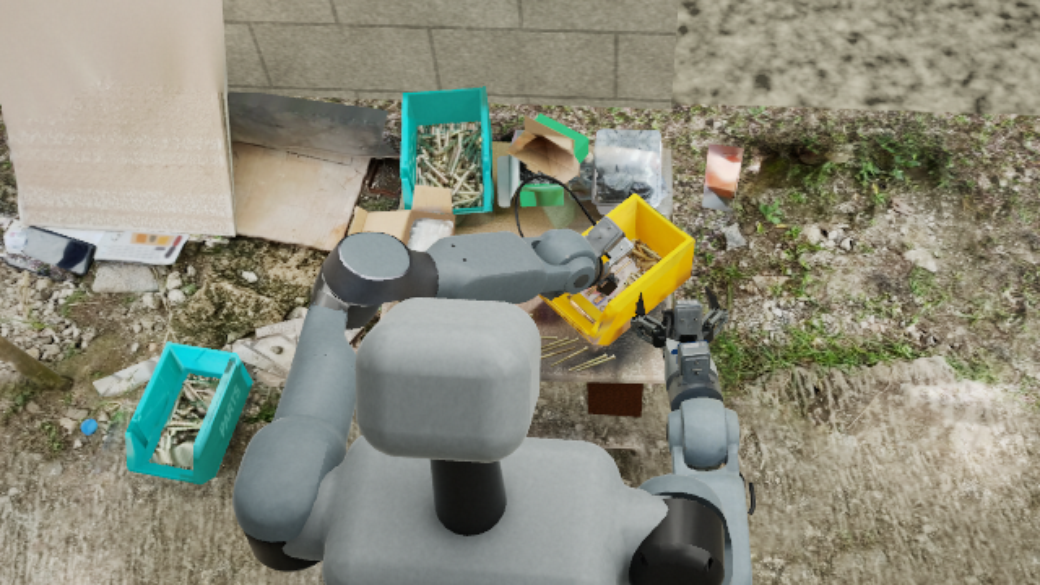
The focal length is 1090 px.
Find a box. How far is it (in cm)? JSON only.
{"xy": [554, 148], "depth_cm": 205.2}
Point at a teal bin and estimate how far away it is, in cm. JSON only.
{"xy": [208, 459], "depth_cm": 199.8}
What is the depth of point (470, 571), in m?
1.071
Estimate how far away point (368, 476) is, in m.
1.133
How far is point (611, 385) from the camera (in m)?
1.960
